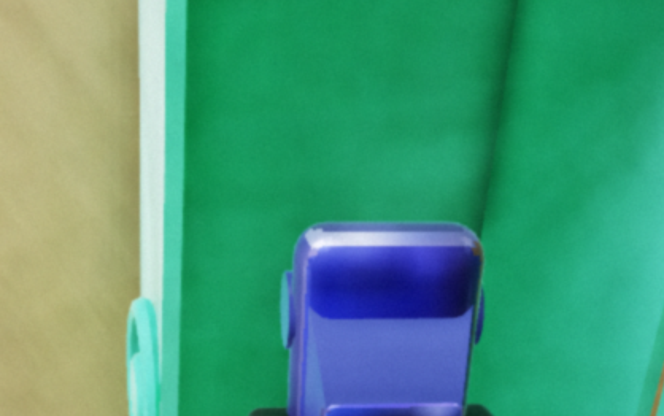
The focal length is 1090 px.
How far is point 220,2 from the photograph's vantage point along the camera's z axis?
186 mm

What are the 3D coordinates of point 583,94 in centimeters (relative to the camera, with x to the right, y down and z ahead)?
(4.0, -1.8, 18.4)

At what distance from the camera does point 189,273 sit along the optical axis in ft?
0.671

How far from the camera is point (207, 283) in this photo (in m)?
0.206

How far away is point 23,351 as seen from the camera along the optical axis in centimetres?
20.4

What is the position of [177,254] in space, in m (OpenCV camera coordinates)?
(-0.020, 0.006, 0.143)

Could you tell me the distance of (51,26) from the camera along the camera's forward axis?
18.3 centimetres

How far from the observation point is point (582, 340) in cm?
18.8

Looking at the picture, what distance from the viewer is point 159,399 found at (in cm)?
15.3

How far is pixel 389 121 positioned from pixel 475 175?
0.021 meters

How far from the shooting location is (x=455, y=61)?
0.664ft

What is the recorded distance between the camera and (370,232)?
5.78 inches

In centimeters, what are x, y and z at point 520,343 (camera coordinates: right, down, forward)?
(3.4, 2.5, 20.7)
